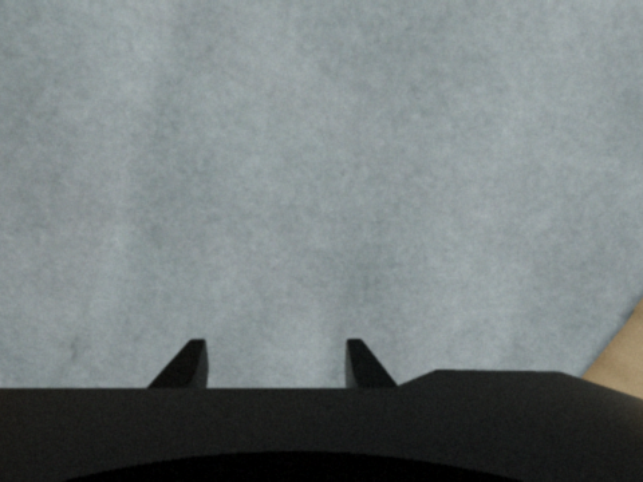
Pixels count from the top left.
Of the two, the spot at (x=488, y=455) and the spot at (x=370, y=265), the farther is the spot at (x=370, y=265).
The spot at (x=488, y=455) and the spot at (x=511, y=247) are 231 mm apart.
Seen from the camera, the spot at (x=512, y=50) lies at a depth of 210 mm.
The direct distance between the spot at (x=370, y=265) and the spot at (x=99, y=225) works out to 114 mm.
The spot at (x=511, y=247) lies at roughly 235 mm from the camera.
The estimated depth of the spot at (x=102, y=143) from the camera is 210 mm.
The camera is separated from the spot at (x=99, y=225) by 220 mm.
